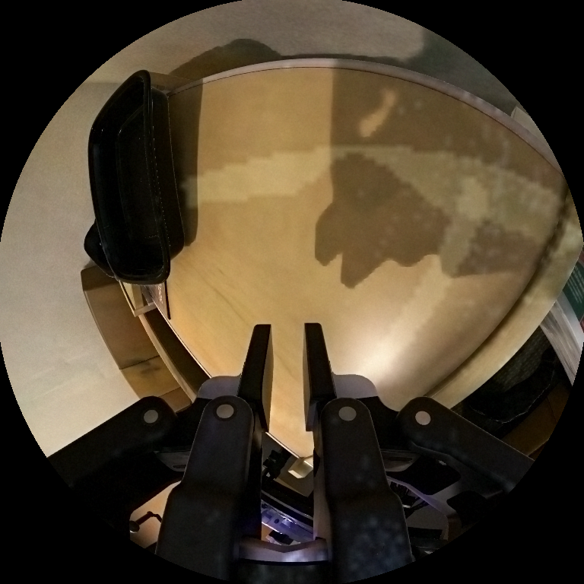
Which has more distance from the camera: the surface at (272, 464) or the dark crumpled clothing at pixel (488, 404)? The dark crumpled clothing at pixel (488, 404), it's more distant.
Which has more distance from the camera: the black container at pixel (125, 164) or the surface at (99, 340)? The surface at (99, 340), it's more distant.
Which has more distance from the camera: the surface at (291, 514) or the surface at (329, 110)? The surface at (291, 514), it's more distant.
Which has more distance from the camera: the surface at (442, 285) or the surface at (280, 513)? The surface at (280, 513), it's more distant.
